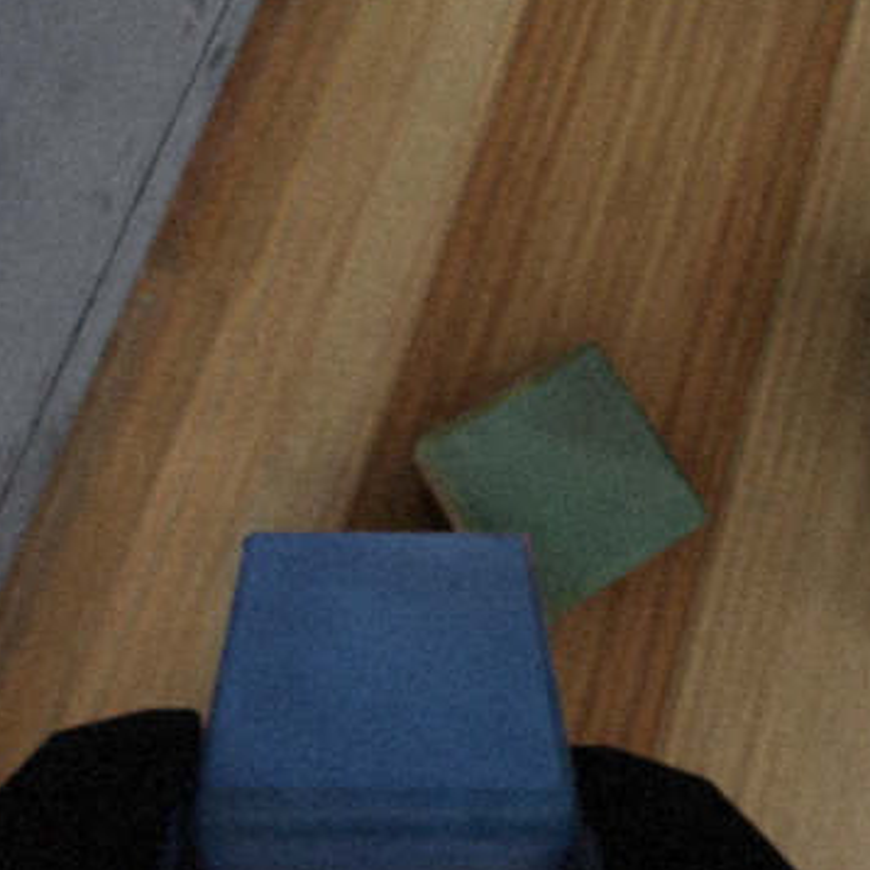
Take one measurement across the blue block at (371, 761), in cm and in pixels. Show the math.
Physical span ~ 2.9 cm
Endpoints: (198, 761), (571, 761)
Apparent span = 571 - 198 = 373 px
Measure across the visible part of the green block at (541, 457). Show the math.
Physical span ~ 2.9 cm
Endpoints: (499, 391), (618, 577)
Apparent span = sqrt((618 - 499)**2 + (577 - 391)**2) = 221 px
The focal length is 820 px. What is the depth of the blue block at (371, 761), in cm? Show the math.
Distance = focal length * physical span / apparent span = 820 * 2.9 / 373 = 6.4 cm
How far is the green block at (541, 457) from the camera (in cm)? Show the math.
Distance = focal length * physical span / apparent span = 820 * 2.9 / 221 = 10.8 cm
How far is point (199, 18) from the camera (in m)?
0.136
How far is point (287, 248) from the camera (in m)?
0.150
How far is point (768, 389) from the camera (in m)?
0.144
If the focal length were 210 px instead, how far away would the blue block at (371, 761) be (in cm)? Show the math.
Distance = focal length * physical span / apparent span = 210 * 2.9 / 373 = 1.6 cm
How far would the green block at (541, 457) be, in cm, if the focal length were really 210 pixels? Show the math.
Distance = focal length * physical span / apparent span = 210 * 2.9 / 221 = 2.8 cm
